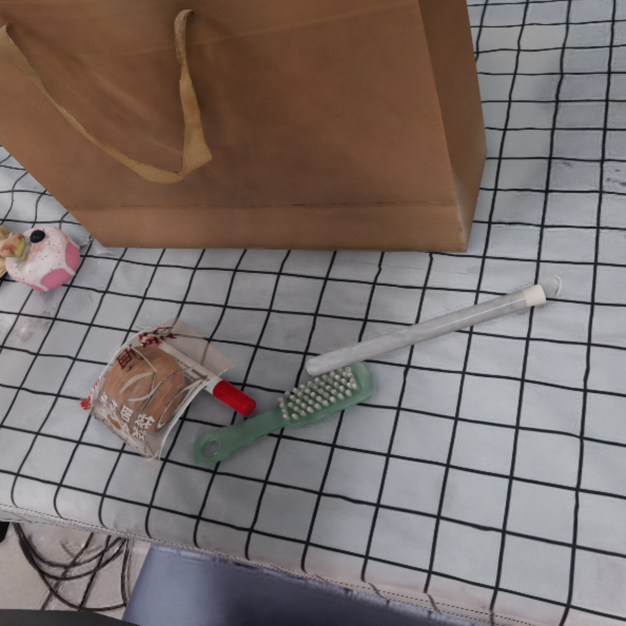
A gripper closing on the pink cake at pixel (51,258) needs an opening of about 3 inches.
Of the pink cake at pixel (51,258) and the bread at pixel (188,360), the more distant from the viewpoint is the pink cake.
